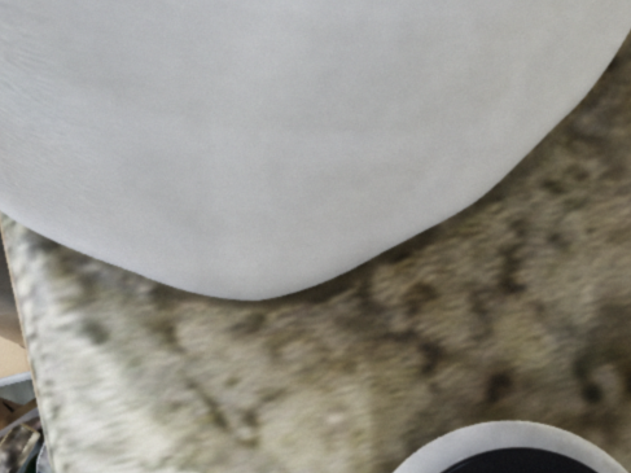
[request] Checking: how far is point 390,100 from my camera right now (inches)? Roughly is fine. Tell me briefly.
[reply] Close to 9 inches.
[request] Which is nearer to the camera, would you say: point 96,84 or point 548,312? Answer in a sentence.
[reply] Point 96,84 is the nearer one.
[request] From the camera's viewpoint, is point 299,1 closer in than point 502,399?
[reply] yes
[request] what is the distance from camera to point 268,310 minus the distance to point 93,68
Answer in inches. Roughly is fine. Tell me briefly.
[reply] Around 4 inches deeper.
